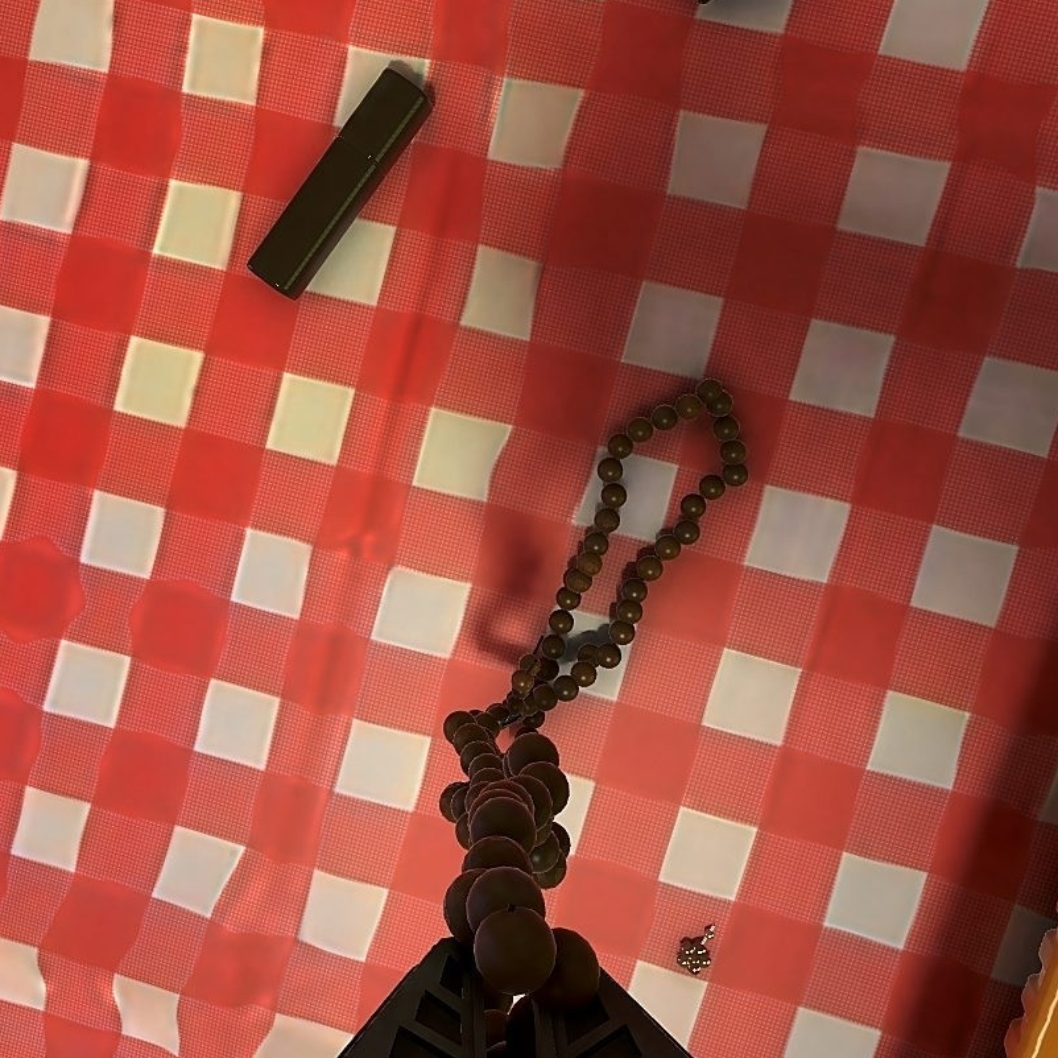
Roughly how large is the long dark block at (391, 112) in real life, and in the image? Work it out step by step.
Real size ≈ 2.5 cm
Endpoints: (362, 153), (413, 83)
Size in the image = √((413 - 362)² + (153 - 83)²) = 87 px
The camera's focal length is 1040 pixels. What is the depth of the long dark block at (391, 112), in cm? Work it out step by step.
Depth = focal length × real size / size in the image = 1040 × 2.5 / 87 = 29.9 cm
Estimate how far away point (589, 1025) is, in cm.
10.2
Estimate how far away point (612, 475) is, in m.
0.32
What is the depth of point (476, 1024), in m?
0.10
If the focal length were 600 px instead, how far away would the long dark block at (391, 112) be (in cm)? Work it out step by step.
Depth = focal length × real size / size in the image = 600 × 2.5 / 87 = 17.2 cm
